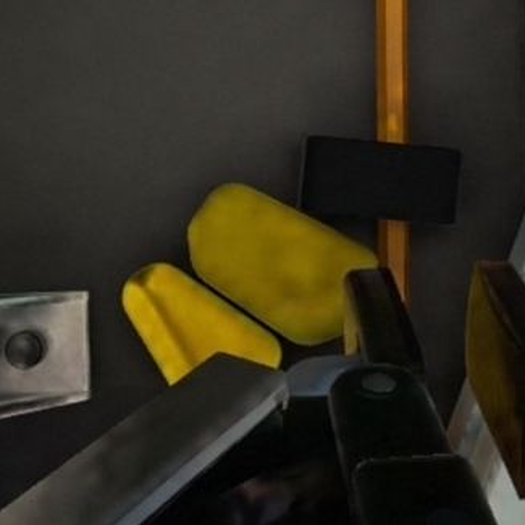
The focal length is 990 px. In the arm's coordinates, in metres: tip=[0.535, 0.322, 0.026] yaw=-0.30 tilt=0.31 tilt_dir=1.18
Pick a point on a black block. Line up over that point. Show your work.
Black block: pixel (378, 193)
Spot straight below the gripper: (375, 286)
Gap right in the picture ≈ 0.002 m
Gap up in the picture ≈ 0.021 m
Picture right, in the arm's axes = (cos(yaw), sin(yaw)) = (cos(-0.30), sin(-0.30)) = (0.955, -0.296)
Picture up, in the arm's axes = (-sin(yaw), cos(yaw)) = (0.296, 0.955)
Move = gap right × picture right + gap up × picture up = 0.002 × (0.955, -0.296) + 0.021 × (0.296, 0.955) = (0.008, 0.019) m
New position = tip + move = (0.535, 0.322) + (0.008, 0.019) = (0.543, 0.341) m
Distance to move = √(0.008² + 0.019²) = 0.021 m
Lined up before the move (within 0.02 m)? 0.021 ≥ 0.02, so no
